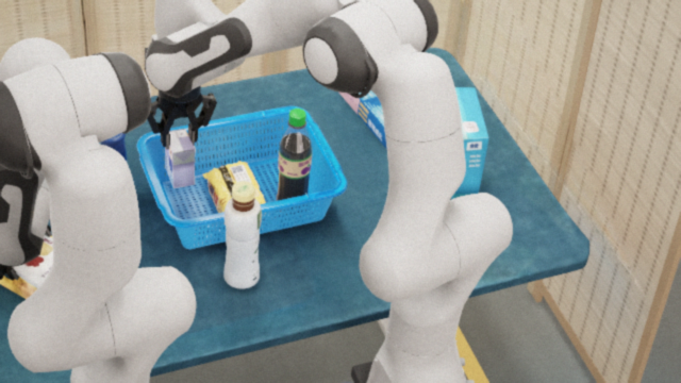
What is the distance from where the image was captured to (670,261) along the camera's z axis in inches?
100.30

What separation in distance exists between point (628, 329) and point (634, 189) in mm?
349

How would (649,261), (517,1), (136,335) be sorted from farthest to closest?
(517,1) → (649,261) → (136,335)

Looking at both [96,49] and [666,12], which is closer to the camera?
[666,12]

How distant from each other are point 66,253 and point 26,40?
280 mm

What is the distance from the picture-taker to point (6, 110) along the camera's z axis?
1.42 metres

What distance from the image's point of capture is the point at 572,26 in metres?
2.72

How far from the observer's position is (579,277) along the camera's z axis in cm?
295.8

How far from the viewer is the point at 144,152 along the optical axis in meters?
2.29

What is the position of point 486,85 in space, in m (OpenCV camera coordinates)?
(0.382, -0.276, 3.154)

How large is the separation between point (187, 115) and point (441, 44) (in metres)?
1.18

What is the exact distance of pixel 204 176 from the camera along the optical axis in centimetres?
236.6

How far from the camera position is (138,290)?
163.3cm

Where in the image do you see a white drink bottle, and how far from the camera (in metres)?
[247,244], 2.115 metres

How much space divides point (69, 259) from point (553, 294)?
183.9cm

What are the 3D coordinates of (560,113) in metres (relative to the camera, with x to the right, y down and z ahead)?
(0.521, -0.186, 2.870)

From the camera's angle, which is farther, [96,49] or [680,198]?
[96,49]

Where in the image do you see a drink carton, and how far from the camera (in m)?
(184, 172), 2.256 m

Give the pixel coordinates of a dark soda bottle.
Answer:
[295,176]

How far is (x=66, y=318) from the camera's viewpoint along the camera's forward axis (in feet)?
5.14
